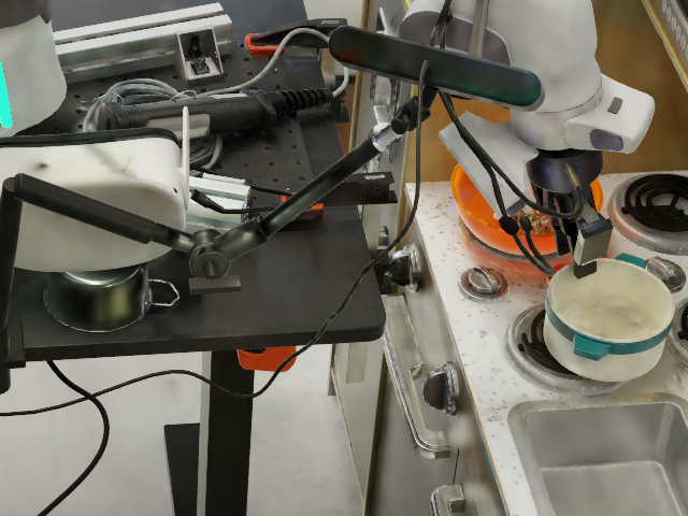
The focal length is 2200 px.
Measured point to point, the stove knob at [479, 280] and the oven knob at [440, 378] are 0.4 ft apart.
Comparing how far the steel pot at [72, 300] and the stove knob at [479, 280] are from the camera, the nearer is the steel pot.
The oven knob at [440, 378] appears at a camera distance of 7.2 ft.
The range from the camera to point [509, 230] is 6.1 ft.
